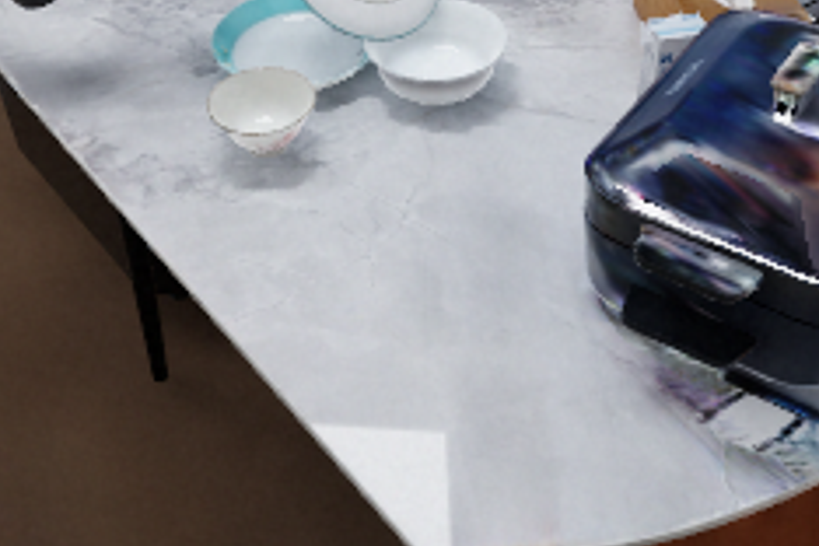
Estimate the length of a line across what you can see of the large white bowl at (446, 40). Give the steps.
Real span: about 15.2 cm
Edge pixels: (387, 83), (503, 22)
Span in pixels = sqrt((503 - 387)^2 + (83 - 22)^2) = 131 px
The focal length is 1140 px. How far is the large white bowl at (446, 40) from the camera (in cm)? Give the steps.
Distance from the camera = focal length * real span / span in pixels = 1140 * 15.2 / 131 = 132.3 cm
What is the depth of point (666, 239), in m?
0.89
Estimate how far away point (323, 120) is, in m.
1.26
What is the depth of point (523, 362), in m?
0.99
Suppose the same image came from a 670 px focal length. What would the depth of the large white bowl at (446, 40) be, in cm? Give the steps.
Distance from the camera = focal length * real span / span in pixels = 670 * 15.2 / 131 = 77.7 cm
